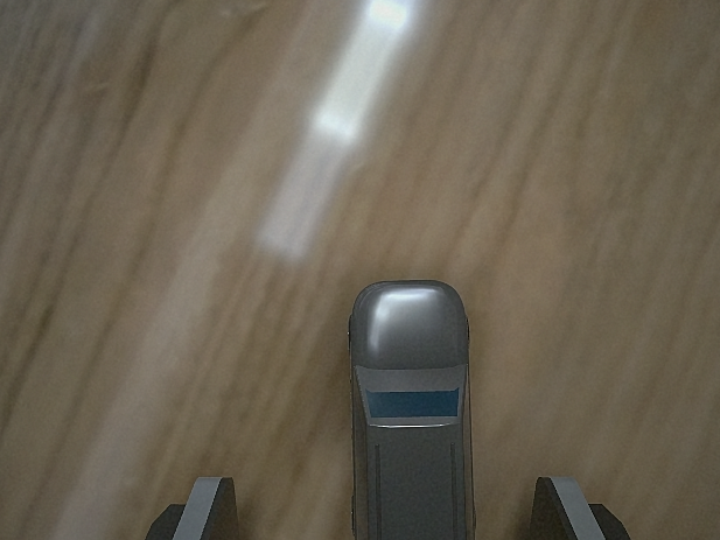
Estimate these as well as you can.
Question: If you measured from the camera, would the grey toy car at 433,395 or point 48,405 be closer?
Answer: That's the grey toy car at 433,395.

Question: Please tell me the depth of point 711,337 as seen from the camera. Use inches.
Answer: It's 5.8 in away.

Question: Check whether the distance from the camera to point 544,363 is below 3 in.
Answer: No

